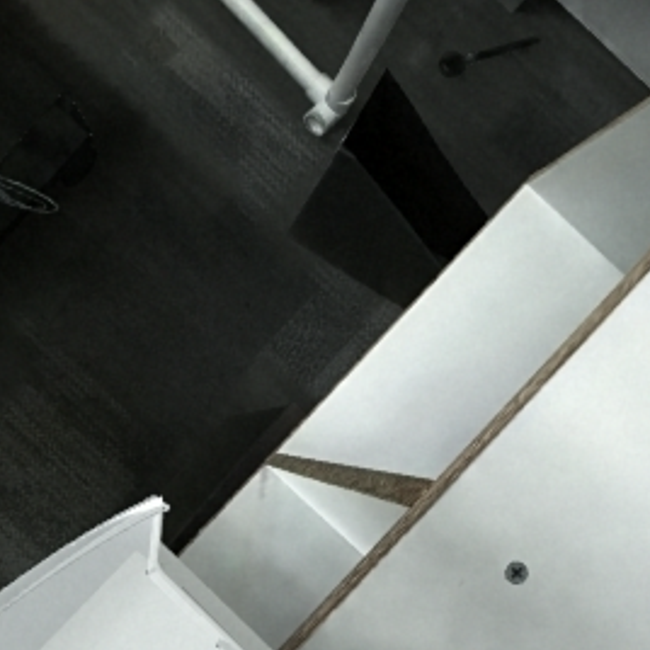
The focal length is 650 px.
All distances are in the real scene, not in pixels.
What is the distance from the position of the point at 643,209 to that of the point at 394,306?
23.91 inches

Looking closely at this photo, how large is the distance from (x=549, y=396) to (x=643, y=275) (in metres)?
0.049

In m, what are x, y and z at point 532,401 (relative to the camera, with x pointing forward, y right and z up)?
(0.228, 0.061, -0.027)

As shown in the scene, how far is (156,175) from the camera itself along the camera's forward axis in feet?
3.490

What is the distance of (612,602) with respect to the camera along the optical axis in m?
0.224

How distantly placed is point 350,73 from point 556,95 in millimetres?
406

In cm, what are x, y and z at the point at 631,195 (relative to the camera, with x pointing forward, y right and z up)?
(53.1, 19.3, 7.8)

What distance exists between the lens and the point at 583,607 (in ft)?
0.726

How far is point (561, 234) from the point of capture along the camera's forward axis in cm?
59.1

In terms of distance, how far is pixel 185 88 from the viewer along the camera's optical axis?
109.9 centimetres

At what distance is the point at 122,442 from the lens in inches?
38.58

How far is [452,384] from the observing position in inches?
21.61

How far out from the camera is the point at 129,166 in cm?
105.5

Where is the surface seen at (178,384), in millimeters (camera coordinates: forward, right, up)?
(1019, -241, -100)

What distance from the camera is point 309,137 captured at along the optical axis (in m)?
1.138
